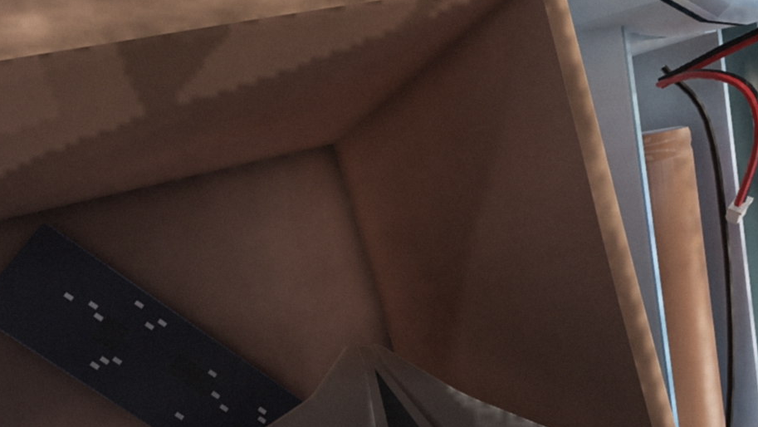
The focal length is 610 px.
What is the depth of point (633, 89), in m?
0.114
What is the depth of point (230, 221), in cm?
12.4
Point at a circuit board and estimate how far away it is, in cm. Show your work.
Pixel: (85, 337)
Edges: (107, 399), (170, 308)
Size in the image = √((170 - 107)² + (399 - 308)²) = 111 px
True size ≈ 2.0 cm
Distance from the camera = focal length × true size / size in the image = 610 × 2.0 / 111 = 11.0 cm
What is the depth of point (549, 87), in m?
0.069
